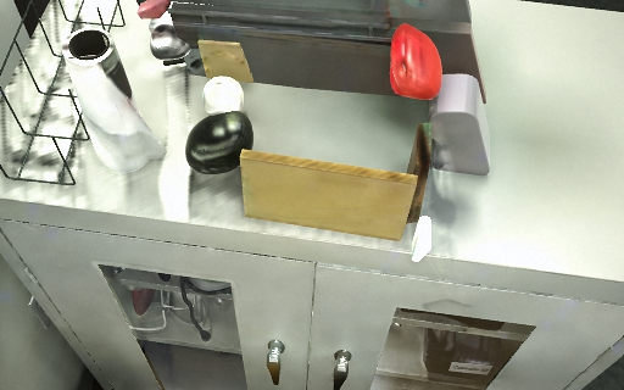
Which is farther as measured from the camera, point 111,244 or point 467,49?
point 111,244

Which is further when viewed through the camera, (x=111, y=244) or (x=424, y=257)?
(x=111, y=244)

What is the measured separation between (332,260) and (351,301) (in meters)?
0.117

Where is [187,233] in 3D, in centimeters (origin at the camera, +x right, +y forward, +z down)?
(-15.6, 85.4, 4.8)

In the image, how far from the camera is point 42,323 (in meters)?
1.433

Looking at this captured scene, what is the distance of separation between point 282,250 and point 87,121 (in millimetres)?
280

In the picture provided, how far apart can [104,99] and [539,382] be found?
81.9 cm

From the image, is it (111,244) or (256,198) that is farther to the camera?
(111,244)

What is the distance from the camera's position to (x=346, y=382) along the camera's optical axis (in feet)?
4.109

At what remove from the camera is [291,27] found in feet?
2.804

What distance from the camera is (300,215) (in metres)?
0.811

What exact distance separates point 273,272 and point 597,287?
40.8 centimetres

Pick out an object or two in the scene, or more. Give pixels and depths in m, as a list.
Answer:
- white cylinder (84,51): 0.747 m
- tan rectangular panel (355,187): 0.748 m
- cabinet door (190,313): 1.090 m
- light grey block (460,151): 0.842 m

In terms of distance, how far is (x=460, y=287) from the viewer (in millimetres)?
872

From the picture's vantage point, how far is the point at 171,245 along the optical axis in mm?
892

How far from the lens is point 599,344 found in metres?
0.964

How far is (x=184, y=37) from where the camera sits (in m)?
0.895

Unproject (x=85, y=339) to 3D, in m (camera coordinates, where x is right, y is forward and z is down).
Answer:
(-0.418, 1.261, 0.267)
